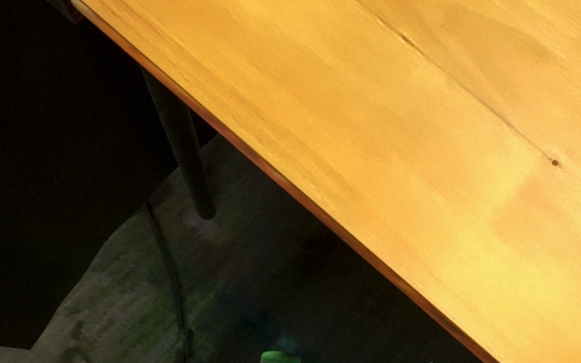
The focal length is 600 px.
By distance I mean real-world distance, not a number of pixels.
Q: Any idea how far the spot at (123, 39) is from the spot at (578, 230)?
A: 1.2 ft
Q: depth from camera for the spot at (388, 344)
A: 4.0 ft
Q: I'm trying to figure out if the spot at (351, 323) or the spot at (578, 230) is closer to the camera. Which?
A: the spot at (578, 230)
